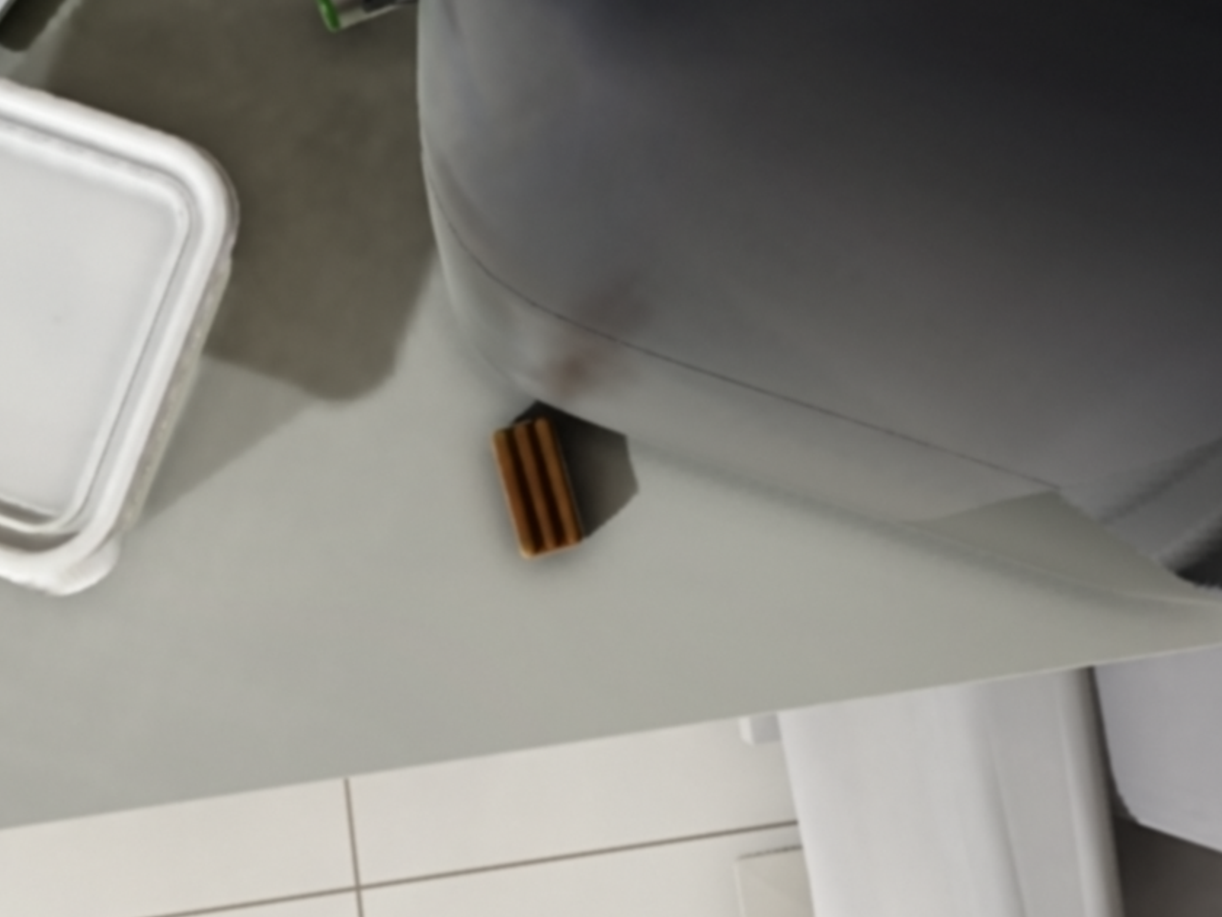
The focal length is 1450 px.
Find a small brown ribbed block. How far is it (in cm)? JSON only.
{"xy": [537, 507], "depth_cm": 42.5}
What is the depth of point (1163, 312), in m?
0.197
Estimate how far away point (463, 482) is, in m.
0.439
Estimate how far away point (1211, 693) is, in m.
0.742
